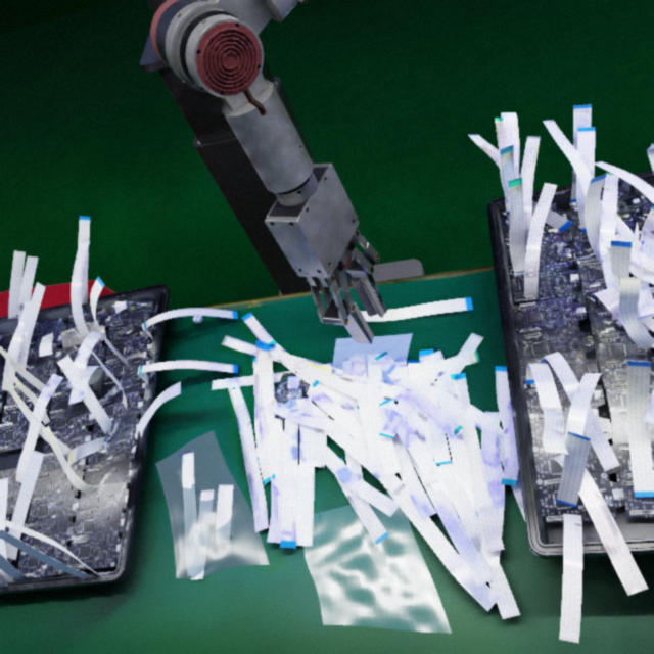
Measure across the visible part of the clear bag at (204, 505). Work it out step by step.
True size ~ 9.5 cm
Endpoints: (168, 513), (244, 497)
Apparent size = sqrt((244 - 168)**2 + (513 - 497)**2) = 78 px
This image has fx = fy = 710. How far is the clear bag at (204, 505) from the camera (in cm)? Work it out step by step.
Distance = focal length * true size / apparent size = 710 * 9.5 / 78 = 86.5 cm
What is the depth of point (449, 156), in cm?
223.0
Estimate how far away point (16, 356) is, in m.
0.997
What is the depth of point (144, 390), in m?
0.938
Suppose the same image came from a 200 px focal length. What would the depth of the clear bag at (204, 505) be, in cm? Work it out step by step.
Distance = focal length * true size / apparent size = 200 * 9.5 / 78 = 24.4 cm
